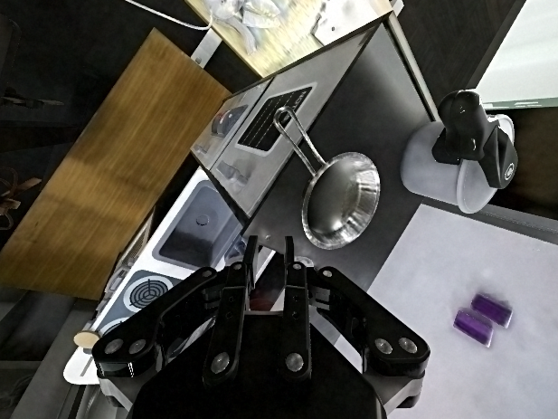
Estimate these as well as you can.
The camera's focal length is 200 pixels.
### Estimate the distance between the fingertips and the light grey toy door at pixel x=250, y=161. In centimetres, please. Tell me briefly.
Approximately 17.5cm.

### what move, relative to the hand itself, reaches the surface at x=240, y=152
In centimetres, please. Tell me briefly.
Shift 6.5cm left, 5.5cm up and 22.9cm forward.

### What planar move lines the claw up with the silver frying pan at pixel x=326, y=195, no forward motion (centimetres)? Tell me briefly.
That's 7.1cm right and 1.3cm up.

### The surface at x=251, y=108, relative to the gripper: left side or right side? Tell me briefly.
That's left.

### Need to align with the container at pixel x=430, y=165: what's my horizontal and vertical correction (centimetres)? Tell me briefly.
Move the gripper 21.6cm right and 4.9cm up.

